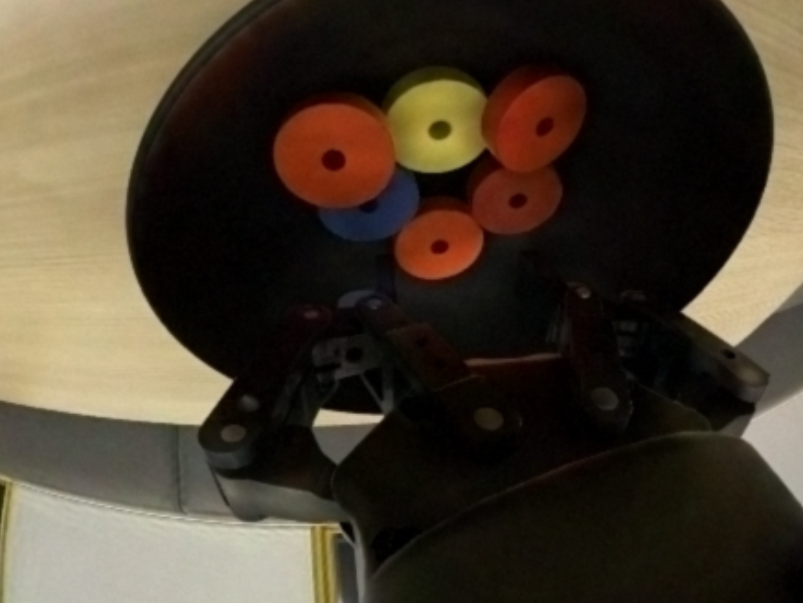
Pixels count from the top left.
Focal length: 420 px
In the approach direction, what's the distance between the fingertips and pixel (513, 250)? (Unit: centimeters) 0.8
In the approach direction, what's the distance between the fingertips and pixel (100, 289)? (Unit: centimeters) 2.1
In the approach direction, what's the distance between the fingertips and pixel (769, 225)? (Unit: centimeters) 3.2
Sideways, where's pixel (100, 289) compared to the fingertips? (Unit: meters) left 0.185
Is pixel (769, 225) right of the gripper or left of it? right
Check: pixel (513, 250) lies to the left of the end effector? no
